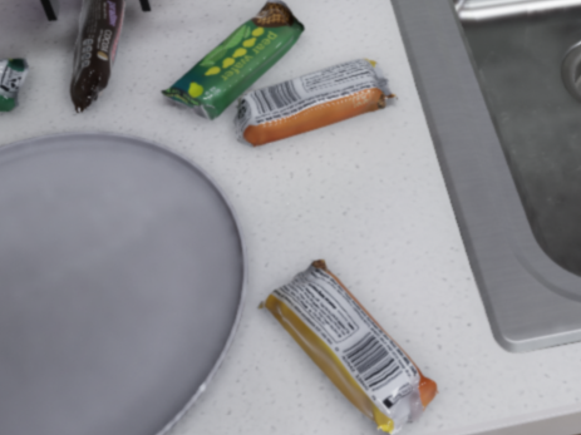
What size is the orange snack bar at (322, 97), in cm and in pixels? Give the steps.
True size ≈ 12.1 cm
Edges: (234, 125), (384, 78)
Size in the image = sqrt((384 - 234)^2 + (125 - 78)^2) = 157 px
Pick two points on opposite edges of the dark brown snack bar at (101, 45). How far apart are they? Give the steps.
True size ≈ 3.2 cm
Edges: (76, 41), (117, 48)
Size in the image = sqrt((117 - 76)^2 + (48 - 41)^2) = 42 px
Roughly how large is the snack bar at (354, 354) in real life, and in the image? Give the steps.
True size ≈ 11.4 cm
Edges: (288, 282), (415, 421)
Size in the image = sqrt((415 - 288)^2 + (421 - 282)^2) = 188 px
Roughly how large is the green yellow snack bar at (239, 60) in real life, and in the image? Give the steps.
True size ≈ 11.9 cm
Edges: (185, 107), (293, 14)
Size in the image = sqrt((293 - 185)^2 + (107 - 14)^2) = 143 px
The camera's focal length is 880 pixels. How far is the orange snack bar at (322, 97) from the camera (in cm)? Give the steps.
Distance from the camera = focal length * true size / size in the image = 880 * 12.1 / 157 = 67.8 cm
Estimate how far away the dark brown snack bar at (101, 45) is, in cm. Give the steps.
Distance from the camera = focal length * true size / size in the image = 880 * 3.2 / 42 = 67.0 cm
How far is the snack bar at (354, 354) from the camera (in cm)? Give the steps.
Distance from the camera = focal length * true size / size in the image = 880 * 11.4 / 188 = 53.4 cm
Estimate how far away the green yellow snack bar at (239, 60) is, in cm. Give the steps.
Distance from the camera = focal length * true size / size in the image = 880 * 11.9 / 143 = 73.2 cm
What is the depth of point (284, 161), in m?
0.64
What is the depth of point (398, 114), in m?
0.67
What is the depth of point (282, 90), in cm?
65.8
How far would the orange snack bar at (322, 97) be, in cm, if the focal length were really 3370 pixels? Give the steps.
Distance from the camera = focal length * true size / size in the image = 3370 * 12.1 / 157 = 259.7 cm
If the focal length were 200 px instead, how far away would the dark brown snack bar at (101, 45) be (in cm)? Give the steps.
Distance from the camera = focal length * true size / size in the image = 200 * 3.2 / 42 = 15.2 cm
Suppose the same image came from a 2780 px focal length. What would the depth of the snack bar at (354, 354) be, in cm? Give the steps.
Distance from the camera = focal length * true size / size in the image = 2780 * 11.4 / 188 = 168.6 cm
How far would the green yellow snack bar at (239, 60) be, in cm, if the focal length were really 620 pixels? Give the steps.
Distance from the camera = focal length * true size / size in the image = 620 * 11.9 / 143 = 51.6 cm
